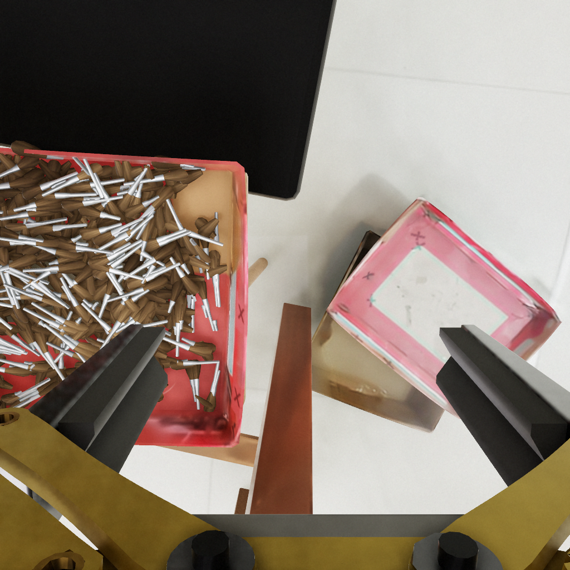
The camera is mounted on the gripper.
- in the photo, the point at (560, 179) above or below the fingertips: above
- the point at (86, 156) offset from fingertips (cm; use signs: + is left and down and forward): 14.2, -6.9, 18.1
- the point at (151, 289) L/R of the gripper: left
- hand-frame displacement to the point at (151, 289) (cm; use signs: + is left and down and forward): 11.3, 3.4, 22.1
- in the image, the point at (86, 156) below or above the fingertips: above
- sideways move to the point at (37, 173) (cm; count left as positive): 19.3
